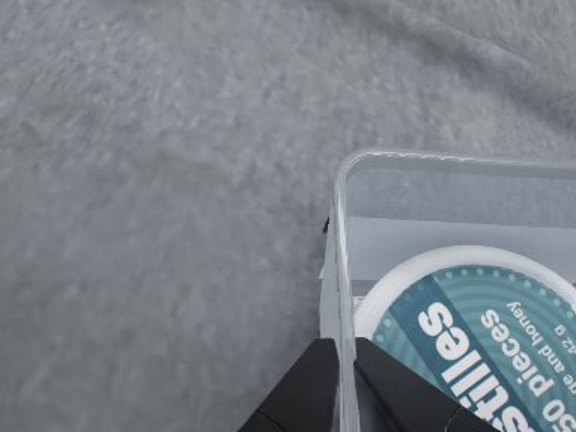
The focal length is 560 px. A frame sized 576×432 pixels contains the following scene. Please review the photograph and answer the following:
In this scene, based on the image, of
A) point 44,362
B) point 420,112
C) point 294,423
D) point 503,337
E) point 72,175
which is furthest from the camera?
point 420,112

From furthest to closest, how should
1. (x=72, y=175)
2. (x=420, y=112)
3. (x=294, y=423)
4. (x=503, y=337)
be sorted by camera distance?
(x=420, y=112)
(x=72, y=175)
(x=503, y=337)
(x=294, y=423)

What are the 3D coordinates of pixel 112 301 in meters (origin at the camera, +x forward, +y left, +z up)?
(0.173, 0.054, -0.026)

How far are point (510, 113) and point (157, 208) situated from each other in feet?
0.454

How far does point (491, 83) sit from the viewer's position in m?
0.215

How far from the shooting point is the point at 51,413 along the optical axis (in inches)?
6.17

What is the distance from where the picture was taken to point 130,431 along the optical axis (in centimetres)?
15.7

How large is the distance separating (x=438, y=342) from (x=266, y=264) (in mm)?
68

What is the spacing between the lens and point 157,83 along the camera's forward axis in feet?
0.676

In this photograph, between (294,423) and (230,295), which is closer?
(294,423)

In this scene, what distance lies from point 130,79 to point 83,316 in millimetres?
88

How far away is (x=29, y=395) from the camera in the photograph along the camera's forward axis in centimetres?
15.8

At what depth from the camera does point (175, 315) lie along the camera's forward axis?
0.173m

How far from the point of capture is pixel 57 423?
15.6 cm

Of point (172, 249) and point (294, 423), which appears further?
point (172, 249)

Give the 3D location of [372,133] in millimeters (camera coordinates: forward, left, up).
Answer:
(206, -31, 31)

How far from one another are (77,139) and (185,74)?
46 mm

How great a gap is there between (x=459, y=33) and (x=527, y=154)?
0.057 metres

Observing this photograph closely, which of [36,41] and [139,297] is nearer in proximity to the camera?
[139,297]

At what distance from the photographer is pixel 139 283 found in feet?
0.577

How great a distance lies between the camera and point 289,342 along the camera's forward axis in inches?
6.85

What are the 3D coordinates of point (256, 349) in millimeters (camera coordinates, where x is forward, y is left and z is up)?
(172, 10, -41)
